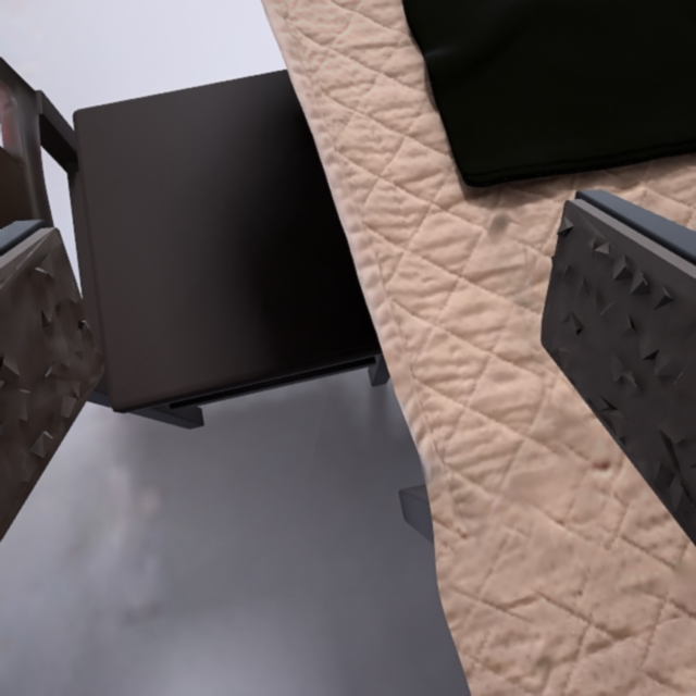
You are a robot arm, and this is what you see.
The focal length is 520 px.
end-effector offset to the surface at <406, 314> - 4.3 centimeters right; 8.4 centimeters down; 15.4 centimeters forward
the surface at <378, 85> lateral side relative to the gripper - right
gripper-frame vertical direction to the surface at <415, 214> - down
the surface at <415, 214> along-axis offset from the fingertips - 19.2 centimeters
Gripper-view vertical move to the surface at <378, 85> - up
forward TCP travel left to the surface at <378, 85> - 24.8 centimeters
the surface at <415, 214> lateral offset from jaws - 5.2 centimeters right
